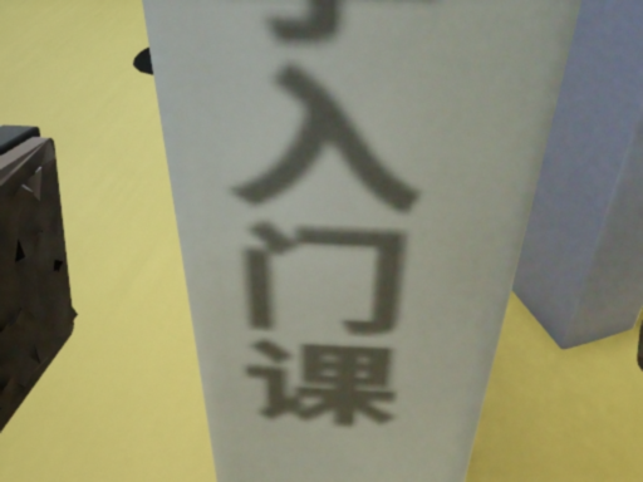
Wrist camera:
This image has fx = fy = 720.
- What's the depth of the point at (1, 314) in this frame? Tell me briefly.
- Around 6.9 cm.
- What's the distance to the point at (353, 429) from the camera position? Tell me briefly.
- Estimated at 9.2 cm.
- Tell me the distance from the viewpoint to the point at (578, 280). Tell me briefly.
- Around 24.8 cm.
